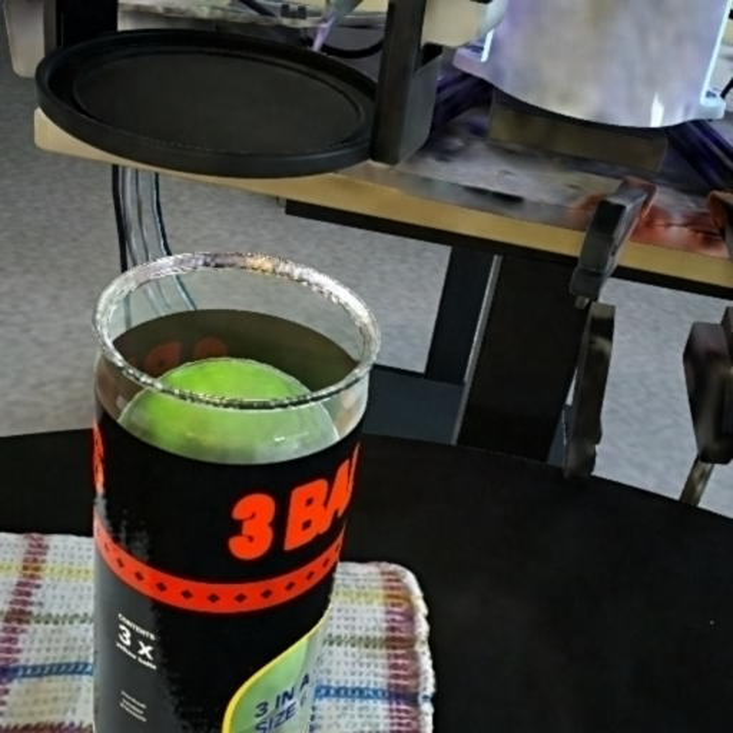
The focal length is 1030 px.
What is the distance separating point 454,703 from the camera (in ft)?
1.500

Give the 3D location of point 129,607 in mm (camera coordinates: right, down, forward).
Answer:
(-66, 67, 287)

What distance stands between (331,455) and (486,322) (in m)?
0.470

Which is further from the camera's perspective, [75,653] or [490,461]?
[490,461]

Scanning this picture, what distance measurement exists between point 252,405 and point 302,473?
0.028 metres

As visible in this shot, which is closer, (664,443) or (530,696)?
(530,696)

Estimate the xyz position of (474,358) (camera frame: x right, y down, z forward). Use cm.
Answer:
(8.0, -0.6, 76.2)

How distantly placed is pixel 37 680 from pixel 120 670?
14.6cm

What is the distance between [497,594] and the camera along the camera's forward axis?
0.517m

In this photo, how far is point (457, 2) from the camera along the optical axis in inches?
7.96

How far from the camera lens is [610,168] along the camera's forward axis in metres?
0.682

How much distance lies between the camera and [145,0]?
67.1 cm

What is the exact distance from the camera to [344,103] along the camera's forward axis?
0.249 metres

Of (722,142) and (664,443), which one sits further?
(664,443)

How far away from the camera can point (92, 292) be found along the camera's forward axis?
216.1 centimetres

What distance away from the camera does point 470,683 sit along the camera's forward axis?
0.468 m

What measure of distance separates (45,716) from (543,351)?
1.406 ft
